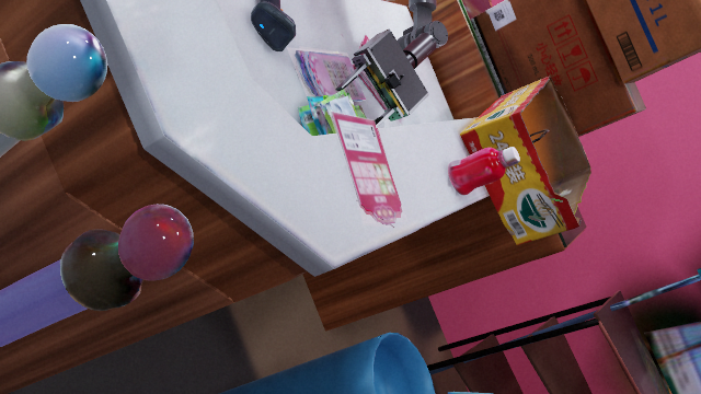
Q1. Which of the yellow red cardboard box at (550, 141) and the red card packet at (362, 170) is at the front, depth-wise?
A. the yellow red cardboard box B. the red card packet
A1. B.

Q2. Tell me the distance between the camera and the black handheld barcode scanner at (284, 27).
A. 1.28 metres B. 2.10 metres
A2. A.

Q3. Length of the red drink bottle at (467, 176)?
A. 0.03 metres B. 0.12 metres C. 0.02 metres D. 0.06 metres
A3. B.

Q4. Check whether the width of the red drink bottle at (467, 176) is under 0.04 metres.
A. No B. Yes
A4. A.

